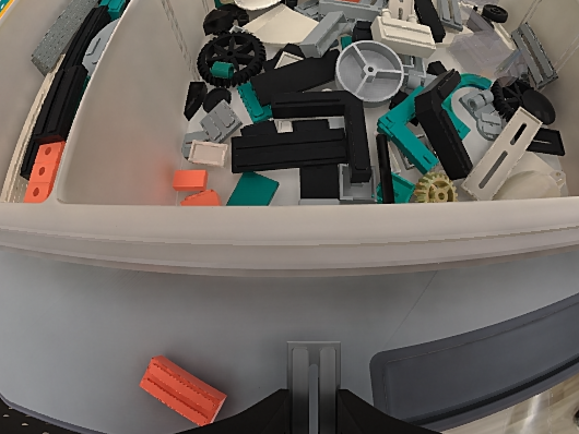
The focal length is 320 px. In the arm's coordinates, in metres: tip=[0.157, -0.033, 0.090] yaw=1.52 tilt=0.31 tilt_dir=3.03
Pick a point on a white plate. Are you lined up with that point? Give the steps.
White plate: at (484, 192)
Where the gripper would land: (312, 380)
Gap right in the image ≈ 0.079 m
Gap up in the image ≈ 0.078 m
Image right, in the arm's axes = (cos(yaw), sin(yaw)) = (cos(1.52), sin(1.52)) = (0.051, 0.999)
Image up, in the arm's axes = (-sin(yaw), cos(yaw)) = (-0.999, 0.051)
Move = gap right × image right + gap up × image up = 0.079 × (0.051, 0.999) + 0.078 × (-0.999, 0.051) = (-0.074, 0.083) m
New position = tip + move = (0.157, -0.033) + (-0.074, 0.083) = (0.083, 0.050) m
Length of the move = √((-0.074)² + 0.083²) = 0.111 m
Lined up (within 0.02 m)? 0.111 ≥ 0.02, so no
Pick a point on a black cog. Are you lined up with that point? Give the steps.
Black cog: at (212, 47)
Where the gripper would land: (312, 380)
Gap right in the image ≈ -0.055 m
Gap up in the image ≈ 0.160 m
Image right, in the arm's axes = (cos(yaw), sin(yaw)) = (cos(1.52), sin(1.52)) = (0.051, 0.999)
Image up, in the arm's axes = (-sin(yaw), cos(yaw)) = (-0.999, 0.051)
Move = gap right × image right + gap up × image up = -0.055 × (0.051, 0.999) + 0.160 × (-0.999, 0.051) = (-0.163, -0.047) m
New position = tip + move = (0.157, -0.033) + (-0.163, -0.047) = (-0.006, -0.080) m
Length of the move = √((-0.163)² + (-0.047)²) = 0.170 m
Lined up (within 0.02 m)? 0.170 ≥ 0.02, so no
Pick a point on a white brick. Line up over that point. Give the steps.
White brick: at (402, 32)
Where the gripper would land: (312, 380)
Gap right in the image ≈ 0.044 m
Gap up in the image ≈ 0.155 m
Image right, in the arm's axes = (cos(yaw), sin(yaw)) = (cos(1.52), sin(1.52)) = (0.051, 0.999)
Image up, in the arm's axes = (-sin(yaw), cos(yaw)) = (-0.999, 0.051)
Move = gap right × image right + gap up × image up = 0.044 × (0.051, 0.999) + 0.155 × (-0.999, 0.051) = (-0.153, 0.052) m
New position = tip + move = (0.157, -0.033) + (-0.153, 0.052) = (0.004, 0.019) m
Length of the move = √((-0.153)² + 0.052²) = 0.162 m
Lined up before moving (within 0.02 m)? 0.162 ≥ 0.02, so no
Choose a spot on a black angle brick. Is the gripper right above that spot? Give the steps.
Black angle brick: at (325, 107)
Where the gripper would land: (312, 380)
Gap right in the image ≈ 0.005 m
Gap up in the image ≈ 0.113 m
Image right, in the arm's axes = (cos(yaw), sin(yaw)) = (cos(1.52), sin(1.52)) = (0.051, 0.999)
Image up, in the arm's axes = (-sin(yaw), cos(yaw)) = (-0.999, 0.051)
Move = gap right × image right + gap up × image up = 0.005 × (0.051, 0.999) + 0.113 × (-0.999, 0.051) = (-0.113, 0.011) m
New position = tip + move = (0.157, -0.033) + (-0.113, 0.011) = (0.044, -0.022) m
Length of the move = √((-0.113)² + 0.011²) = 0.114 m
Lined up (within 0.02 m)? 0.114 ≥ 0.02, so no
